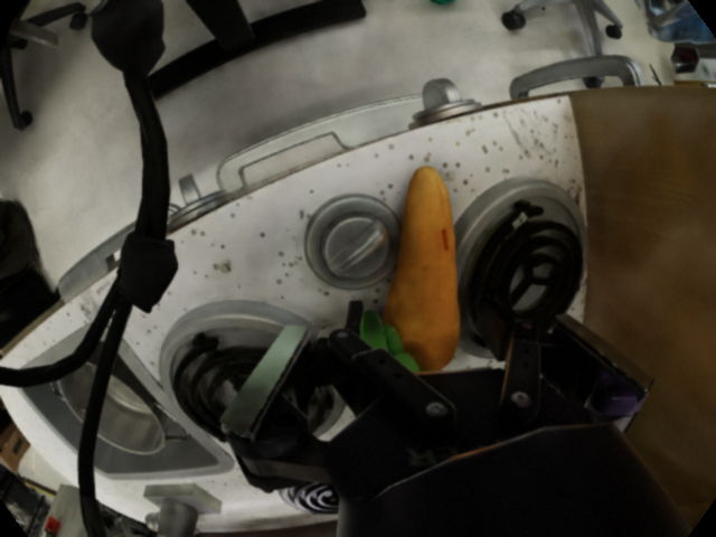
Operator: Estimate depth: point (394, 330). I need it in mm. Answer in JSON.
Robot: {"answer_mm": 147}
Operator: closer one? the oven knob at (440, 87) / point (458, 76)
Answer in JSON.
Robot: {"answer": "oven knob at (440, 87)"}
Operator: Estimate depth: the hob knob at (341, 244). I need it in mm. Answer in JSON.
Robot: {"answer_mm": 145}
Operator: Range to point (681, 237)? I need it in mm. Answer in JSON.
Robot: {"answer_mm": 94}
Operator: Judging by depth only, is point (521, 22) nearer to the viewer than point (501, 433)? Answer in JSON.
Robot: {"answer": false}
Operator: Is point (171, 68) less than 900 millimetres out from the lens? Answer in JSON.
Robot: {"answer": true}
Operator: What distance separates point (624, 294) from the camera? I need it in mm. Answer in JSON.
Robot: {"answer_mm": 158}
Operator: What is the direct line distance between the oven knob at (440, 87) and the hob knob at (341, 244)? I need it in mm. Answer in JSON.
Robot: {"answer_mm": 129}
